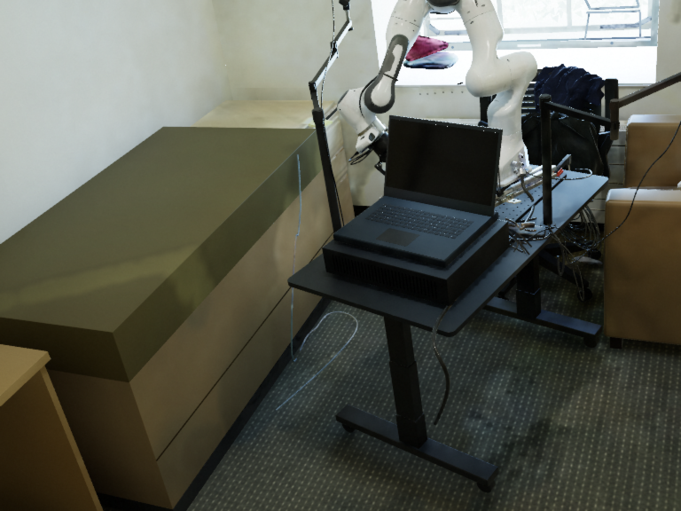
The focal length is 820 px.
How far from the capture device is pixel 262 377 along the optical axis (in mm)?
3124

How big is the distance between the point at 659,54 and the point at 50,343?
2.580 metres

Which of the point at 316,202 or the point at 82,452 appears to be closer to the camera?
the point at 82,452

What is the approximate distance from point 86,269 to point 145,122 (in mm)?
1154

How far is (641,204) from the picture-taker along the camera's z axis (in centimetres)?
274.1

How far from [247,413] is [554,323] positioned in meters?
1.209

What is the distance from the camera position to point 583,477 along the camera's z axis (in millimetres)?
2581

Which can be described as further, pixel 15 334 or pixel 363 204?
pixel 363 204

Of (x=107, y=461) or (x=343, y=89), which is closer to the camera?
(x=107, y=461)

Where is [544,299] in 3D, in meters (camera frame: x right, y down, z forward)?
(0.853, 0.183, 3.442)

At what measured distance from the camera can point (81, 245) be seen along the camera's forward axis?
109.27 inches

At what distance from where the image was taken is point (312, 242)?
11.300 ft

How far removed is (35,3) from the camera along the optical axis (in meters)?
2.957

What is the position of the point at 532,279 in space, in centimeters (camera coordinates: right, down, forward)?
(72.5, 8.9, 311.1)

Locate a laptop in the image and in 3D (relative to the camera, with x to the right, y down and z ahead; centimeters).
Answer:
(422,194), at (25.5, -18.9, 256.5)

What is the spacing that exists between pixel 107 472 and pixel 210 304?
2.058 ft

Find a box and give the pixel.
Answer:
(444, 280)

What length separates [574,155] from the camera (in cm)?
327.5

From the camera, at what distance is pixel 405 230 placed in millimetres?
2439
